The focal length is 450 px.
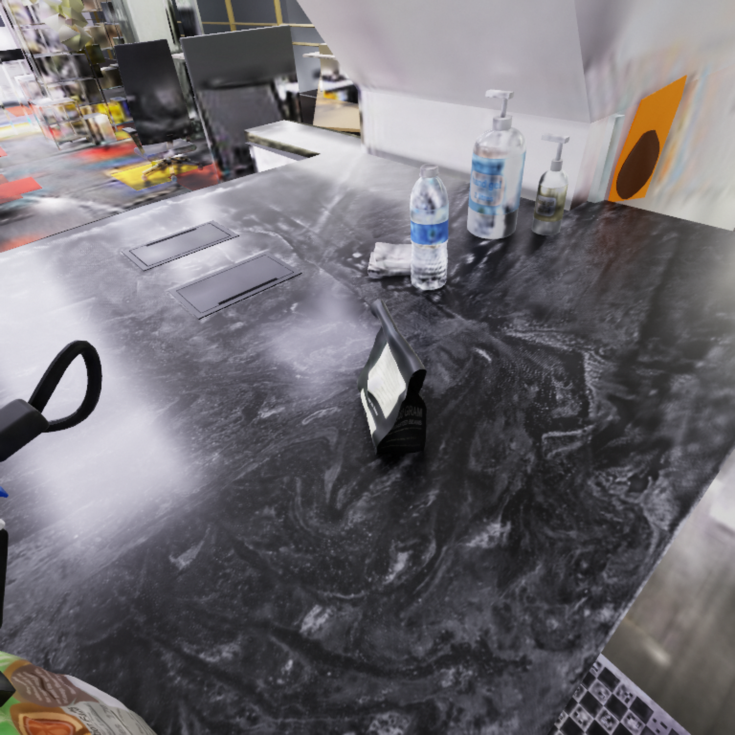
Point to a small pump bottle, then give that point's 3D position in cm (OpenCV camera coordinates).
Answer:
(544,211), at (35.8, -31.8, 92.0)

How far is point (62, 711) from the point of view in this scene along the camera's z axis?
0.270 metres

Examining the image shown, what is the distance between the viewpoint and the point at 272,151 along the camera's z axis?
1687 millimetres

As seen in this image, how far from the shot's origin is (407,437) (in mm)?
535

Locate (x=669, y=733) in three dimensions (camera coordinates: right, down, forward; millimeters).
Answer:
(342, 414, 513)

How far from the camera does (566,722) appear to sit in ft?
1.720

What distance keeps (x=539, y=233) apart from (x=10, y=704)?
1.012 metres

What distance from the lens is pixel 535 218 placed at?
3.104ft

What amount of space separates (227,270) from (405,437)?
579mm

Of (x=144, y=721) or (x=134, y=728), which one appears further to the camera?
(x=144, y=721)

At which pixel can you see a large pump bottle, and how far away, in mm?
(486, 181), 880 mm

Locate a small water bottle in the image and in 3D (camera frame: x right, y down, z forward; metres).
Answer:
(434, 268), at (0.118, -0.173, 0.790)

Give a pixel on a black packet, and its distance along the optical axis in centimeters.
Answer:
(386, 381), 54.0 centimeters

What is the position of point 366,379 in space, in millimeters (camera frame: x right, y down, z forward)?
(-2, 16, 588)

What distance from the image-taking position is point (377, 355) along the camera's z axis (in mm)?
565

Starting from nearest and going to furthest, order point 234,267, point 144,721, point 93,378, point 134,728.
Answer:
point 93,378, point 134,728, point 144,721, point 234,267

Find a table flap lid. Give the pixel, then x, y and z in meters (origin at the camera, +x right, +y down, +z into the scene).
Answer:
(230, 278), at (-0.270, -0.174, 0.892)

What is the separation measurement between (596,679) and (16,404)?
683mm

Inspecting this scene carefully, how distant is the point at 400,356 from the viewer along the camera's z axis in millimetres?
485

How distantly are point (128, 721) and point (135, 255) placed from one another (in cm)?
91.1

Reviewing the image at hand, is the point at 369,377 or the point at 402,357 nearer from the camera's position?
the point at 402,357

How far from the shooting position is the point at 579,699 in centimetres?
54.1
